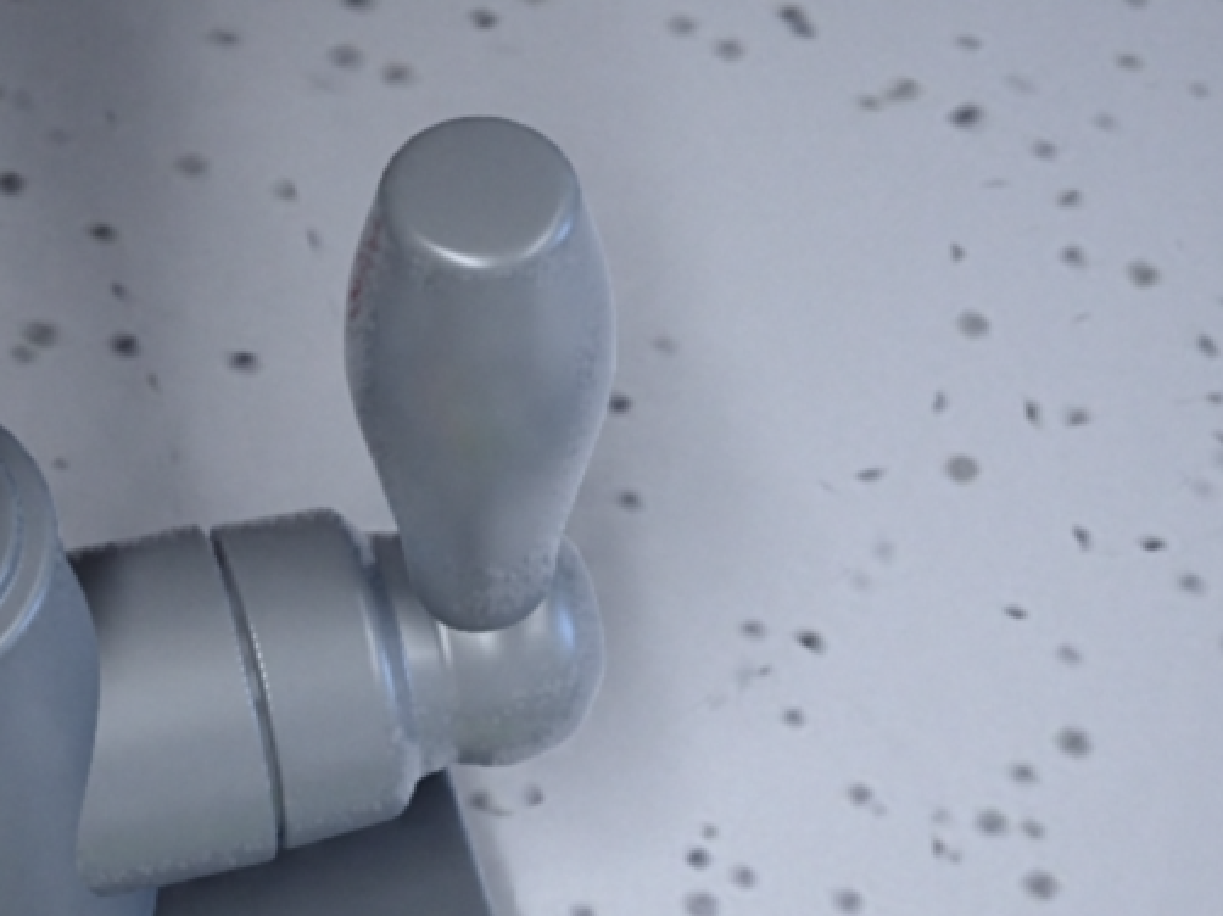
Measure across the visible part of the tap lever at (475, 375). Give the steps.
Actual size ≈ 2.1 cm
Opposite edges: (345, 375), (613, 375)
Apparent size = 613 - 345 = 268 px
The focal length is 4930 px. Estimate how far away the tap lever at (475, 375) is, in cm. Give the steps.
Depth = focal length · actual size / apparent size = 4930 · 2.1 / 268 = 38.6 cm
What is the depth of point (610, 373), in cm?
39.5
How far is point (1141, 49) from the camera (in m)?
0.519
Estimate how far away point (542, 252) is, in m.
0.378
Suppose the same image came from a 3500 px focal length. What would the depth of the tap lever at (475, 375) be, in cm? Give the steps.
Depth = focal length · actual size / apparent size = 3500 · 2.1 / 268 = 27.4 cm
